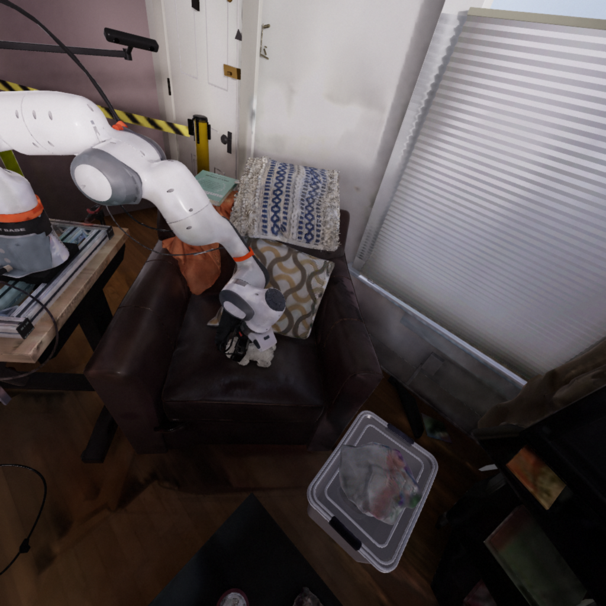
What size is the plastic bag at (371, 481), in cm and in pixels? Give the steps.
True size ≈ 25.7 cm
Edges: (346, 497), (405, 461)
Apparent size = √((405 - 346)² + (497 - 461)²) = 69 px
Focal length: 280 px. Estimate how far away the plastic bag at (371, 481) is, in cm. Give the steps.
Depth = focal length × true size / apparent size = 280 × 25.7 / 69 = 104.3 cm
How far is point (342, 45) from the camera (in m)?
1.179
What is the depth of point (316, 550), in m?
1.064
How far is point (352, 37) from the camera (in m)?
1.141
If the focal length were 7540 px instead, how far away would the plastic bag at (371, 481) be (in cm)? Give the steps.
Depth = focal length × true size / apparent size = 7540 × 25.7 / 69 = 2808.4 cm
